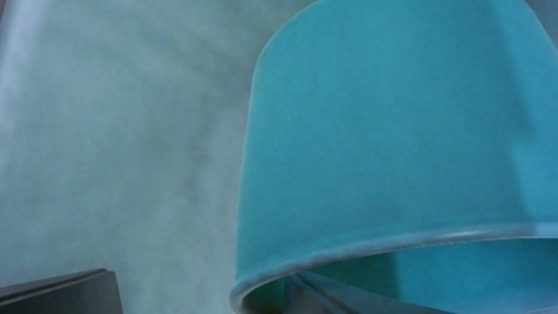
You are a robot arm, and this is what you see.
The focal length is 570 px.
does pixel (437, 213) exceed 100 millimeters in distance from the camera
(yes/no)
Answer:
No.
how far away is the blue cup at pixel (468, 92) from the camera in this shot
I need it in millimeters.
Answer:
68
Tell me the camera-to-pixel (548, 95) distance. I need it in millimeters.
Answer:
71
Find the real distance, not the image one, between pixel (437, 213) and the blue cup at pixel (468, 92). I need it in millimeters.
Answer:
16
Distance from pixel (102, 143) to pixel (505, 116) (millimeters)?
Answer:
79
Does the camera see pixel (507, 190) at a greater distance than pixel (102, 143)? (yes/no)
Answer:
No.
